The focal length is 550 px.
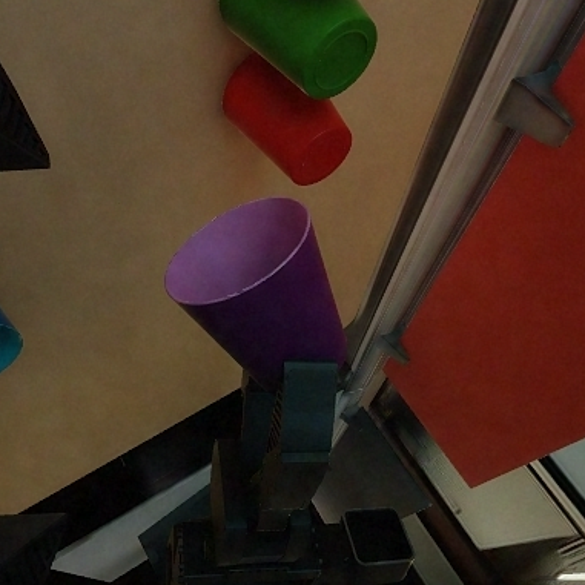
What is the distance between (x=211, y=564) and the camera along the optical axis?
1.186 feet

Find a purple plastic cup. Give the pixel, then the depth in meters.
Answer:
(251, 252), 0.305 meters

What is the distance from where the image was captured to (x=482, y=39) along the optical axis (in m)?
0.565

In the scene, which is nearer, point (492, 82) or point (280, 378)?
point (280, 378)

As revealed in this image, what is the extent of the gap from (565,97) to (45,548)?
1.908ft

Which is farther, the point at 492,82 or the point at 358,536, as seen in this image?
the point at 492,82

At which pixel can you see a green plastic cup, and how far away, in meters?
(295, 6), 0.330 meters

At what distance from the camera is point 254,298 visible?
23.6 centimetres

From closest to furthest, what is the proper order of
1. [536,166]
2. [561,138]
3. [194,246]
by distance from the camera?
1. [194,246]
2. [561,138]
3. [536,166]

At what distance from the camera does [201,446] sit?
1446mm

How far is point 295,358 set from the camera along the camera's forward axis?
26.7 cm

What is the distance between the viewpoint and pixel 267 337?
0.253 metres

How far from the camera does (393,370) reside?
118.7 cm

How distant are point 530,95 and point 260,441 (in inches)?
17.15

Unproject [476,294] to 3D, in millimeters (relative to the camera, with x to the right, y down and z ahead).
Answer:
(267, 5, 814)

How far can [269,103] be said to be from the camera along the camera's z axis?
0.407 m

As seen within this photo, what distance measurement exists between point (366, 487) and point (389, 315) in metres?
1.014

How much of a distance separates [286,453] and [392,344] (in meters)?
0.858

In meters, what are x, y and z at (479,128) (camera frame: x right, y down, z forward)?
(0.202, -0.175, 0.620)
